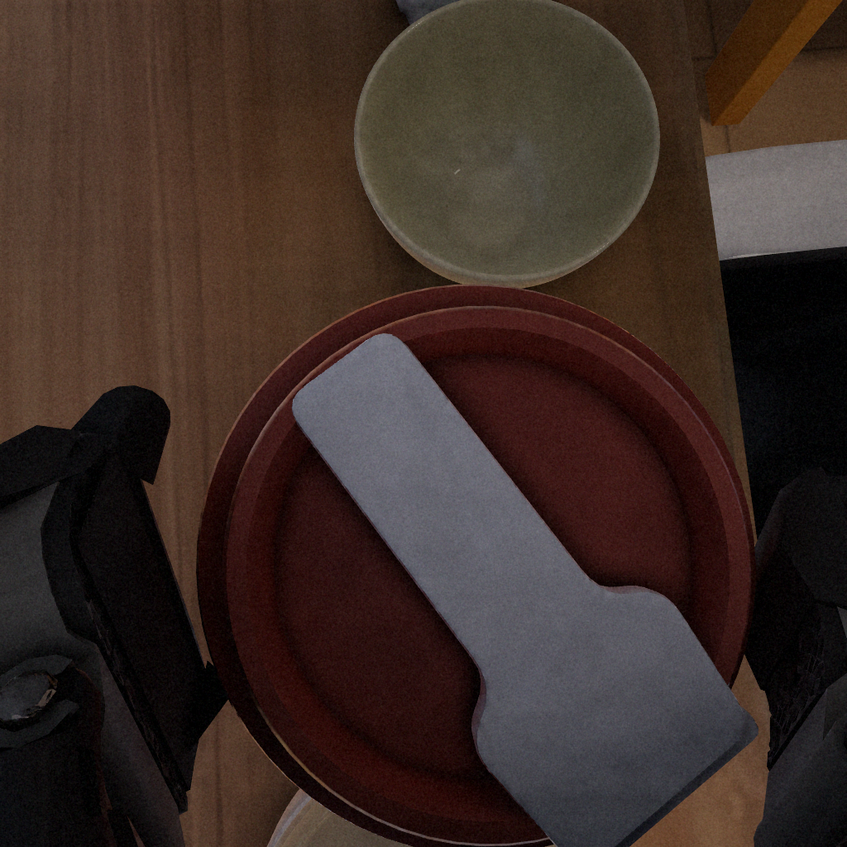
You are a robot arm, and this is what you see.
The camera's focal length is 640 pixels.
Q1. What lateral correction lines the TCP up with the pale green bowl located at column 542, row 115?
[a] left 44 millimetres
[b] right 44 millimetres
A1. b

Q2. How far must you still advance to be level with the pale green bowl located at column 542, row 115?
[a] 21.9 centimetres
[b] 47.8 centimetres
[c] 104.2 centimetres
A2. a

